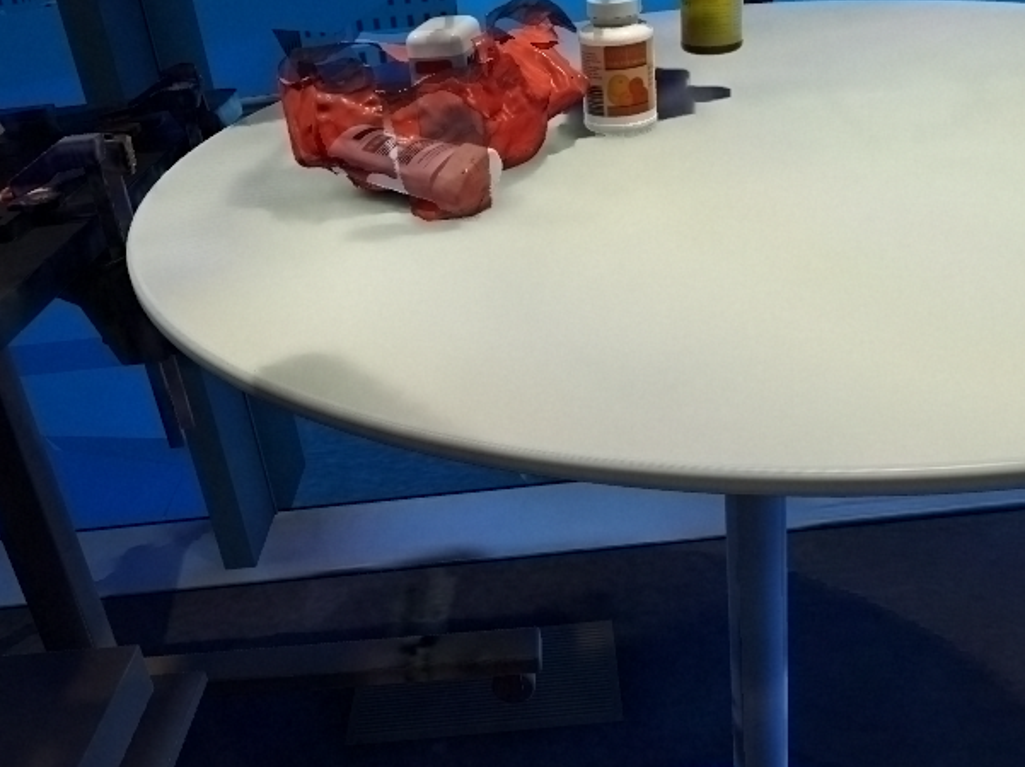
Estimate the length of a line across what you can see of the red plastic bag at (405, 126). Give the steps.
True span ≈ 21.9 cm
Opposite edges: (293, 153), (589, 83)
Apparent span = √((589 − 293)² + (153 − 83)²) = 304 px
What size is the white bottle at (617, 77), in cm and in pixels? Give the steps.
True span ≈ 7.9 cm
Opposite edges: (614, 24), (622, 134)
Apparent span = √((622 − 614)² + (134 − 24)²) = 110 px
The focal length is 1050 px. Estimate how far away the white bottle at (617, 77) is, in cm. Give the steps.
Distance = focal length × true span ÷ apparent span = 1050 × 7.9 ÷ 110 = 75.4 cm
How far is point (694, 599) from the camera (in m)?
1.852
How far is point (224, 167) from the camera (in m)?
0.804
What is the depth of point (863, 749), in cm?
152.2
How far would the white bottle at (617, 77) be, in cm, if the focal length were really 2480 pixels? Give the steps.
Distance = focal length × true span ÷ apparent span = 2480 × 7.9 ÷ 110 = 178.1 cm
